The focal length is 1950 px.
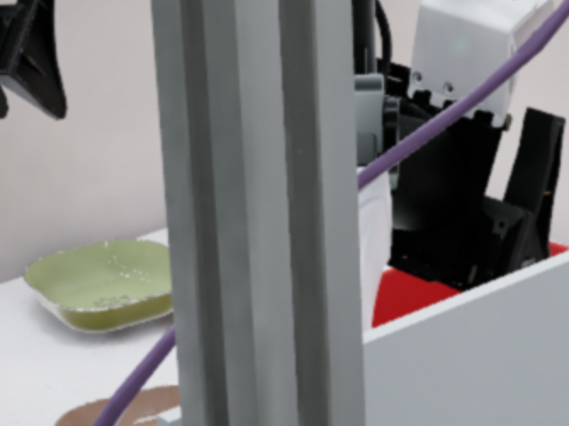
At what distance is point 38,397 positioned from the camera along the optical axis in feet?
5.422

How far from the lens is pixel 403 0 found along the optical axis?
199.0 cm

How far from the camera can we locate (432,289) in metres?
1.708

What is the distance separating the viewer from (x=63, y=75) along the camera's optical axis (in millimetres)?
1855

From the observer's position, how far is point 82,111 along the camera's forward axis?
74.03 inches

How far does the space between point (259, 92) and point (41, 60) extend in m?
1.054

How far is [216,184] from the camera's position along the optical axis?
39.3 cm

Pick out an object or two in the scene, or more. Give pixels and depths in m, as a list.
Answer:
- green dish (85, 279): 1.856 m

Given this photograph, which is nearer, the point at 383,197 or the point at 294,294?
the point at 294,294

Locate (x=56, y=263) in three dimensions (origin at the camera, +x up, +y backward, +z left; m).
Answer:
(-0.048, -1.846, 0.214)

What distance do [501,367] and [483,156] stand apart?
1.497 feet

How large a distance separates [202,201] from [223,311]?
0.078ft

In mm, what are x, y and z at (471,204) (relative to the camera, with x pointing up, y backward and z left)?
(4, -977, -94)

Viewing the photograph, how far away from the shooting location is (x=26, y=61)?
4.587ft

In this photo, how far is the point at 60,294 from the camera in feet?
6.030

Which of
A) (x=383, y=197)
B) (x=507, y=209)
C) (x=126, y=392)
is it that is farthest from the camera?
(x=507, y=209)

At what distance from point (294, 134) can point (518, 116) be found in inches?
59.78

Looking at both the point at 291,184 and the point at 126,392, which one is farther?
the point at 126,392
